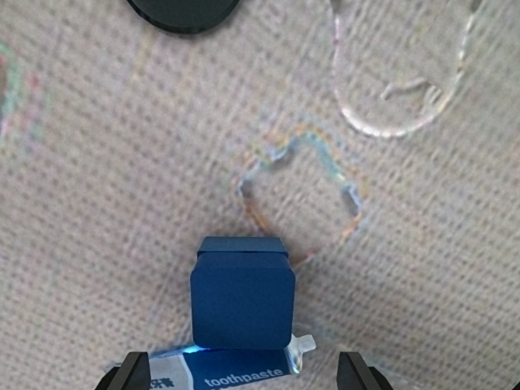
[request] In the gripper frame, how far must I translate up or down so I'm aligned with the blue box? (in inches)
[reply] 0.4 inches up
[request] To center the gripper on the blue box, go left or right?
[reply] Left
